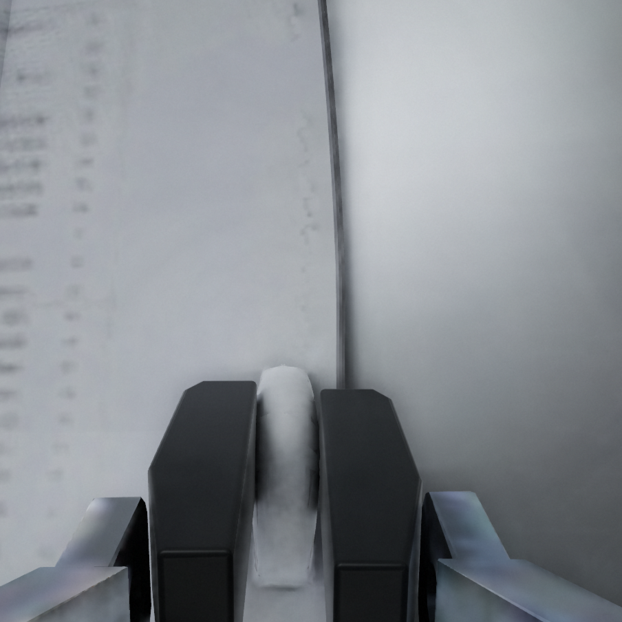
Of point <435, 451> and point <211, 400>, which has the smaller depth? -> Point <211, 400> is the nearer one.
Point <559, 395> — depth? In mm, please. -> It's 139 mm away.
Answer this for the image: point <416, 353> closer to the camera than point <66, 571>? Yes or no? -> No.
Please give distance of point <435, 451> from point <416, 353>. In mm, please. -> Estimated: 18 mm.
